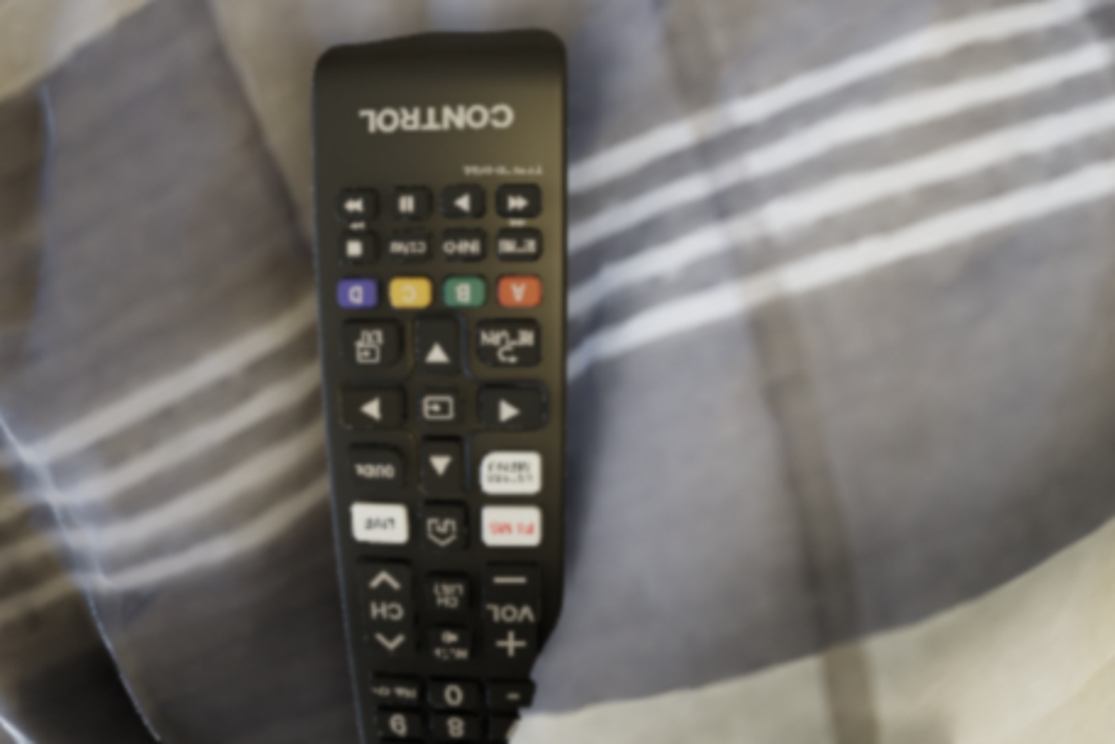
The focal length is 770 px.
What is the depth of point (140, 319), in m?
0.13
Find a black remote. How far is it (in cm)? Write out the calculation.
Pixel: (473, 532)
Edges: (325, 430), (567, 430)
Size in the image = 567 - 325 = 242 px
Real size ≈ 4.2 cm
Distance = focal length · real size / size in the image = 770 · 4.2 / 242 = 13.4 cm
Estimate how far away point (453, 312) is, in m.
0.13
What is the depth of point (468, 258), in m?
0.12
